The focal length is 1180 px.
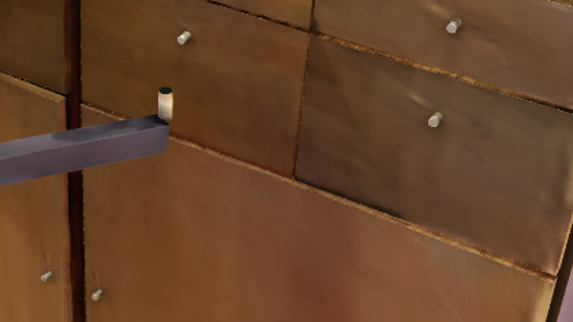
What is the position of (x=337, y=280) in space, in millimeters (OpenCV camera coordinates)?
(68, 162, 1631)

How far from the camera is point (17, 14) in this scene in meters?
1.675

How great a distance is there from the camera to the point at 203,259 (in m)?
1.737

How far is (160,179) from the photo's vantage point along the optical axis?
1698 millimetres

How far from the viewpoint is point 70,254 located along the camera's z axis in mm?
1942

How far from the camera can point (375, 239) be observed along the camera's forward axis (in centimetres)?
156.3

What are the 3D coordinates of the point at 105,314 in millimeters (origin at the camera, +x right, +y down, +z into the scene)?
(-295, 251, 1911)

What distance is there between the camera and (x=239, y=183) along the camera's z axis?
1.629 metres

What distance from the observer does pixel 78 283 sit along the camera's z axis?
1.941 meters

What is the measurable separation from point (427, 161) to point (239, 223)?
320mm

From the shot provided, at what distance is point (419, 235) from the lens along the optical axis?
1.526 meters
